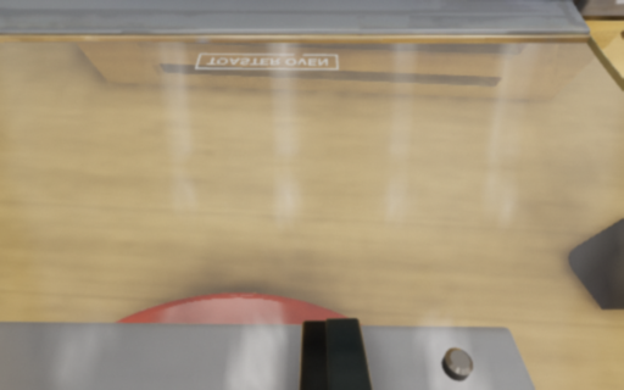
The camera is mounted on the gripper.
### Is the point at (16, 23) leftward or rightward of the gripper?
Left.

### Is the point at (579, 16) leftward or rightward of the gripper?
Right.

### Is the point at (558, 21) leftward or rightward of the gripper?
Right.

